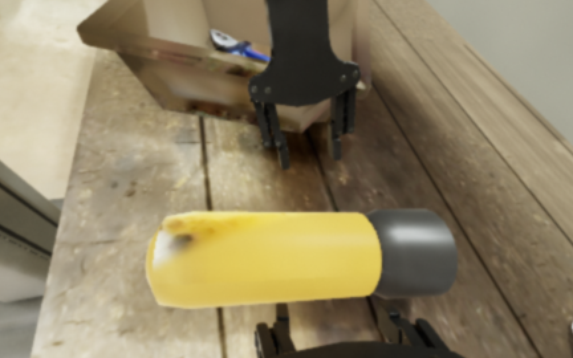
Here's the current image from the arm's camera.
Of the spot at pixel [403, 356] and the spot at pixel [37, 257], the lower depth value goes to the spot at pixel [403, 356].
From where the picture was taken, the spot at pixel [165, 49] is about 29 centimeters away.
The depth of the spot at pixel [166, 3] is 39 centimeters.
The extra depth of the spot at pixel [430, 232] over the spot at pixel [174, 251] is 4 centimeters.
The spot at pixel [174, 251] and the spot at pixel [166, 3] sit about 38 centimeters from each other.
